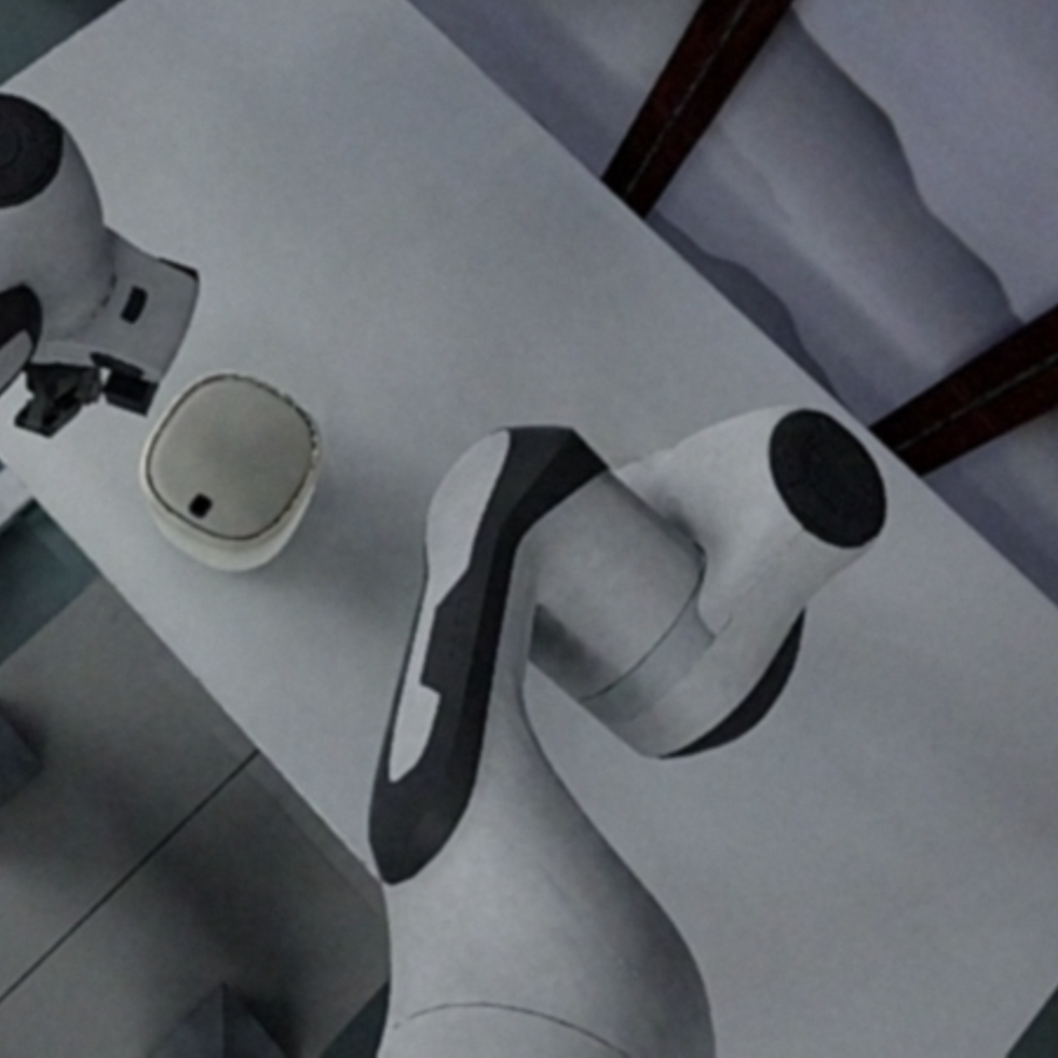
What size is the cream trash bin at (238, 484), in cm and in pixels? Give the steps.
True size ~ 15.4 cm
Edge pixels: (187, 553), (271, 384)
Size in pixels = sqrt((271 - 187)**2 + (553 - 384)**2) = 189 px
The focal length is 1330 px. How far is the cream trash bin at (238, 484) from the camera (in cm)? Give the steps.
Distance from the camera = focal length * true size / size in pixels = 1330 * 15.4 / 189 = 108.4 cm
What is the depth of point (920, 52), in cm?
122.5
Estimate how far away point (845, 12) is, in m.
1.281
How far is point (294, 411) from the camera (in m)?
1.051
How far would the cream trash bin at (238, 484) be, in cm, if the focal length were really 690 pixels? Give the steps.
Distance from the camera = focal length * true size / size in pixels = 690 * 15.4 / 189 = 56.2 cm
